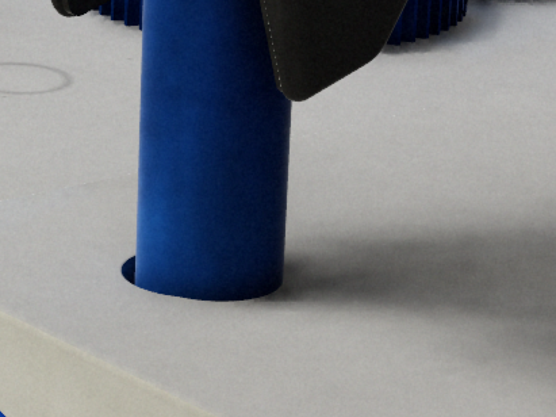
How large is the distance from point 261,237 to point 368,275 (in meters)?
0.016

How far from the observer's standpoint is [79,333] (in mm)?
304

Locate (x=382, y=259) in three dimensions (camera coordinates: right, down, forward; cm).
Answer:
(1.1, 0.5, 33.0)

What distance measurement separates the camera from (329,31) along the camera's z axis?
0.296 meters

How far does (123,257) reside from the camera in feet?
1.069

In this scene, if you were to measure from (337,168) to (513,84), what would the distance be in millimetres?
93

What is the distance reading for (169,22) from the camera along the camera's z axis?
0.308 meters

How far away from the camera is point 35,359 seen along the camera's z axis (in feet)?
1.003

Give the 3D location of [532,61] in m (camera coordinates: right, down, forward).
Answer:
(0.038, -0.022, 0.460)

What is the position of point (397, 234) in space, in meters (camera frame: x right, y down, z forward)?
(0.013, 0.003, 0.338)

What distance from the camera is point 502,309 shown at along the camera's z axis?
31.8 cm

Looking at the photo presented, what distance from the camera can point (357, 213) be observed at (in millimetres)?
345

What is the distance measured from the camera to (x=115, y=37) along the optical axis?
18.06 inches

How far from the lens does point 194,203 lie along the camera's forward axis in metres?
0.312
